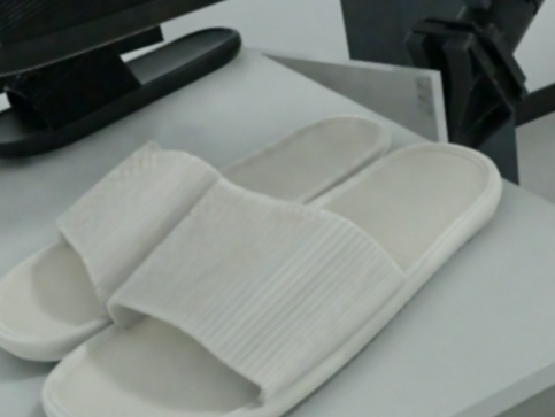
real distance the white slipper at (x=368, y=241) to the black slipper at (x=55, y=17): 21.9 centimeters
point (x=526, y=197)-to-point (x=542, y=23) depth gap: 194.6 centimeters
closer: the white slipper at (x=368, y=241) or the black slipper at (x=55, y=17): the white slipper
